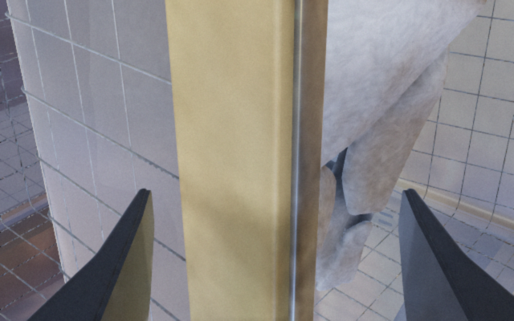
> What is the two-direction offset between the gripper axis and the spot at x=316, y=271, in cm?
right by 3.4 cm, down by 17.0 cm
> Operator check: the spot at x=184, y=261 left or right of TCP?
left
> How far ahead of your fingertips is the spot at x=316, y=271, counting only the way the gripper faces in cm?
18.3 cm
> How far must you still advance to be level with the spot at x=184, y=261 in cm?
4.4 cm
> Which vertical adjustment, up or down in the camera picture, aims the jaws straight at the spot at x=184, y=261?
down
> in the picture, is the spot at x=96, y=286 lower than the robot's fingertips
yes
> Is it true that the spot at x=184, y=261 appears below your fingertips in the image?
yes
